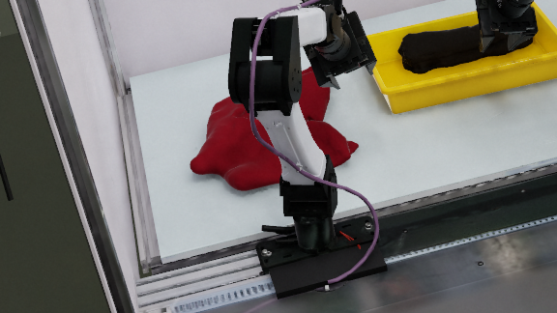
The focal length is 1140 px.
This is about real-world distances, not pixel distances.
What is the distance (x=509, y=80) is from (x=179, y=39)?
0.74 metres

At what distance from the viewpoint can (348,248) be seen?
6.080 ft

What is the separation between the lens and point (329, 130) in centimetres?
208.1

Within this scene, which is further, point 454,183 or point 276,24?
point 454,183

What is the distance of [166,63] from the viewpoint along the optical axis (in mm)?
2535

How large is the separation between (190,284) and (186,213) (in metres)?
0.21

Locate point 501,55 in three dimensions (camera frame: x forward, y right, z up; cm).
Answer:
(231.8, 45.4, 20.6)

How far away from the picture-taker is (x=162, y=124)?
91.80 inches

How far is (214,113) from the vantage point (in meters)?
2.22

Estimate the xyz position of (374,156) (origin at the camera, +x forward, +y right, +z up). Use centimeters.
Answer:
(209.4, 17.7, 0.1)

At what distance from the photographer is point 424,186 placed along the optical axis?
1983mm

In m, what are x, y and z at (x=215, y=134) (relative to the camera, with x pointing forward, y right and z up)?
(2.138, -0.119, 0.041)

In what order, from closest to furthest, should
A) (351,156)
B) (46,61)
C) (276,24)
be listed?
(46,61)
(276,24)
(351,156)

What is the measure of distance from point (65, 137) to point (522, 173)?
95.0cm

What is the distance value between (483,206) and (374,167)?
23.8 centimetres

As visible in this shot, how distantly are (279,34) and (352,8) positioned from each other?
3.204 ft

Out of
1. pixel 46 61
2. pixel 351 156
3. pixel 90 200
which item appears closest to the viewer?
pixel 46 61

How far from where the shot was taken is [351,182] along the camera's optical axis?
2035 mm

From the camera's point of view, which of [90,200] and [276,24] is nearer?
[90,200]

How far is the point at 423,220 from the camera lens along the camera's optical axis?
1.90 meters

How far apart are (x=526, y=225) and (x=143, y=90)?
975mm

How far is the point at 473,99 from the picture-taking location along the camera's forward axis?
2.20m
